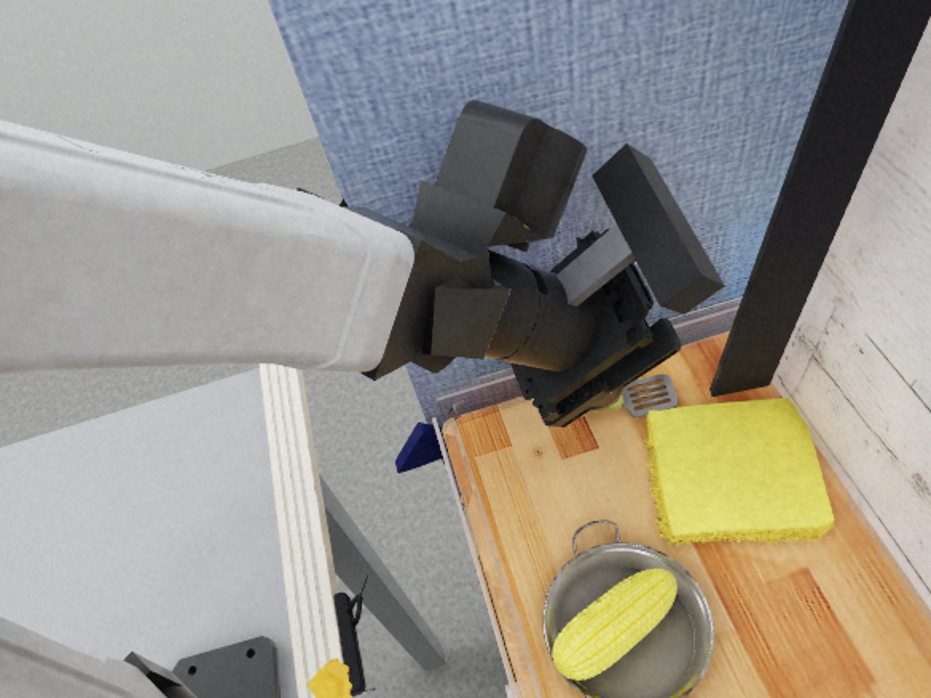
**Question:** Where along the depth axis is the slotted spatula at pixel x=670, y=388, counting from the camera? No need to be exact.
**Answer:** around 20 inches

**Question:** What is the Euclidean distance between the yellow cloth at pixel x=780, y=475 and the slotted spatula at pixel x=670, y=388? No need to be exact.
**Answer:** around 4 inches

**Question:** Edge to edge, how wide is the yellow cloth at pixel x=780, y=475? No need to be exact.
**Answer:** around 5 inches

**Question:** In this picture, how far from the camera is the yellow corn cob at pixel x=584, y=641? No need to be exact.
**Answer:** around 15 inches

